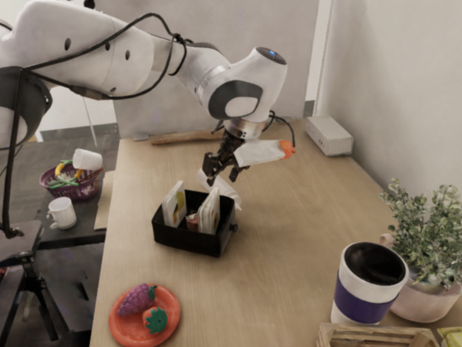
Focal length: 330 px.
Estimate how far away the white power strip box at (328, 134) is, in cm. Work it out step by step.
True size: about 9.8 cm
Edges: (318, 146), (339, 124)
Size in the image = sqrt((339 - 318)^2 + (146 - 124)^2) = 30 px
Distance from the camera = focal length * true size / size in the image = 330 * 9.8 / 30 = 107.8 cm
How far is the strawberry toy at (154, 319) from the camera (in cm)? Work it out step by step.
True size: about 4.4 cm
Edges: (149, 308), (161, 331)
Size in the image = sqrt((161 - 149)^2 + (331 - 308)^2) = 26 px
Distance from the camera = focal length * true size / size in the image = 330 * 4.4 / 26 = 55.8 cm
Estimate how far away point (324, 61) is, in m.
1.173
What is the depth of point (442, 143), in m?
0.707
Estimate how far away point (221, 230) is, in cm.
70.3
